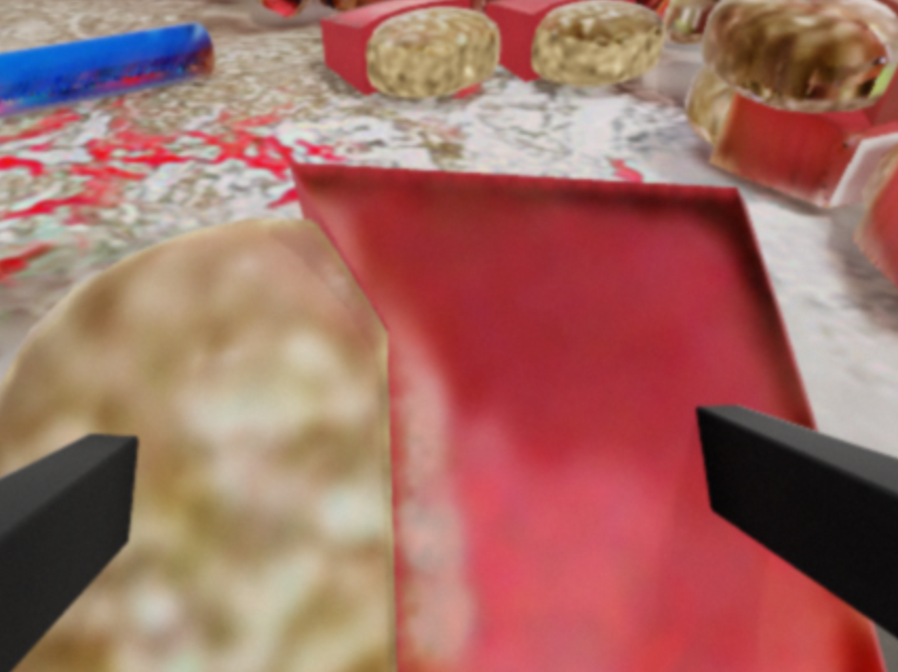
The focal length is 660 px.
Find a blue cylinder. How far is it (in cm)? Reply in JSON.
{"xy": [41, 68], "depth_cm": 30.1}
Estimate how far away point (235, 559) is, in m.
0.062
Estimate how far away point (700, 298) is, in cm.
7.0
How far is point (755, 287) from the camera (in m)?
0.071
